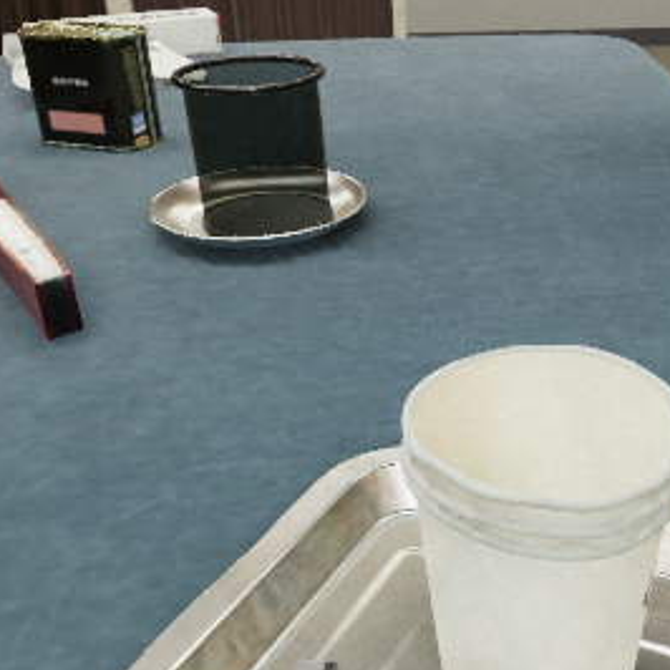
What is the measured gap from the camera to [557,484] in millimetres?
299

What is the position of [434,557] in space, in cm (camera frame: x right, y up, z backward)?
(2.6, -5.8, -25.9)

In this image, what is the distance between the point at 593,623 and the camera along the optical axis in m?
0.24

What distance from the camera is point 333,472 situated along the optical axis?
38.7cm

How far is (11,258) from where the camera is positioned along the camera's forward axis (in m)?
0.58

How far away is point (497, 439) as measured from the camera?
29.4cm

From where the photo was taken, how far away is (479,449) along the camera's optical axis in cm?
29.3

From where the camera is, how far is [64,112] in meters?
0.84

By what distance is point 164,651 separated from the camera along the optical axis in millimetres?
313

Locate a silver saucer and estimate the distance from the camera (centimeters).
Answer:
[170,210], 69.2 centimeters

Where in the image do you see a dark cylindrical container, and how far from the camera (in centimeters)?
[255,102], 60.0 centimeters
